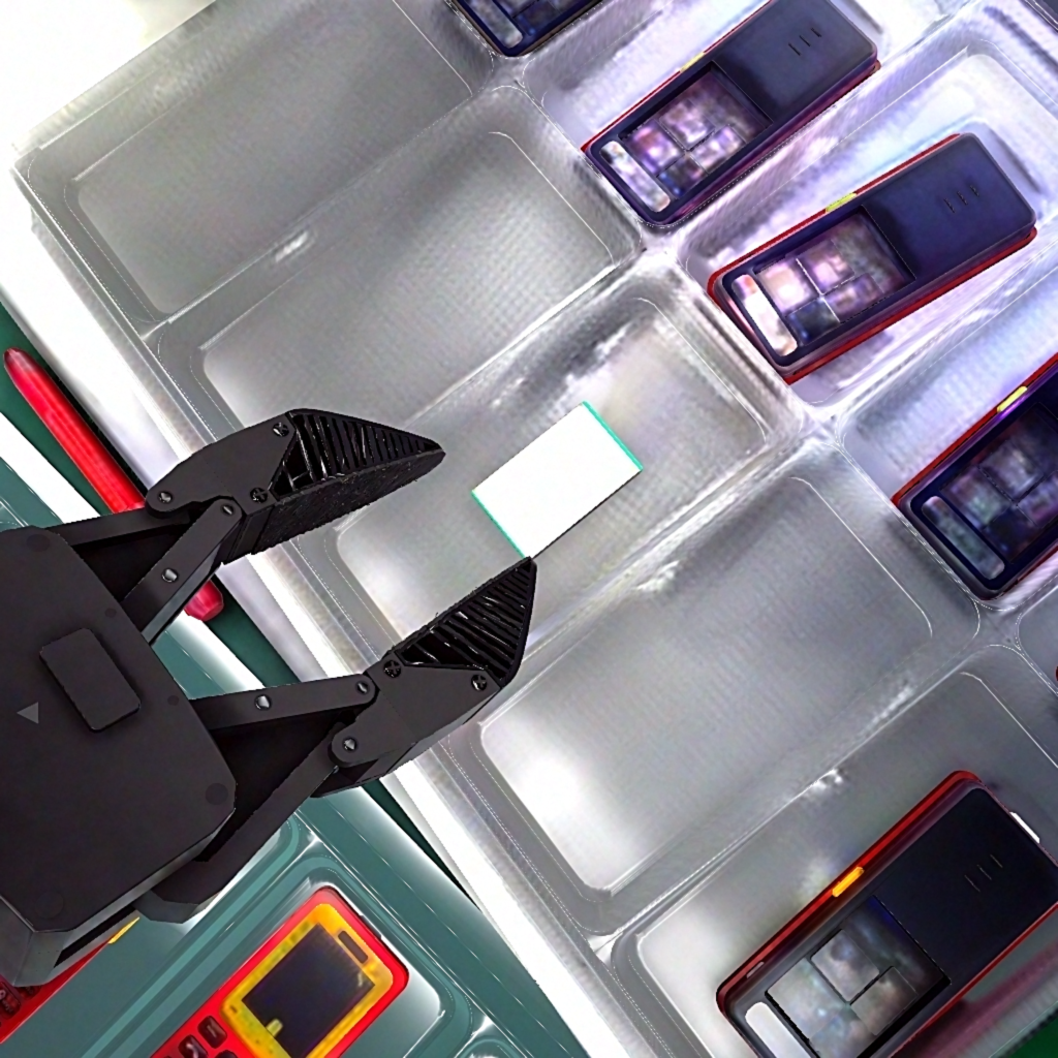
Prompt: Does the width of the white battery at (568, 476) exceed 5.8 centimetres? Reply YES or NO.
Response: NO

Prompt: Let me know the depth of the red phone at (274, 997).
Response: approx. 34.8 centimetres

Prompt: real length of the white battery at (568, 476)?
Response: approx. 5.6 centimetres

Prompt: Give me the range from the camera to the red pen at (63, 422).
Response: approx. 39.4 centimetres

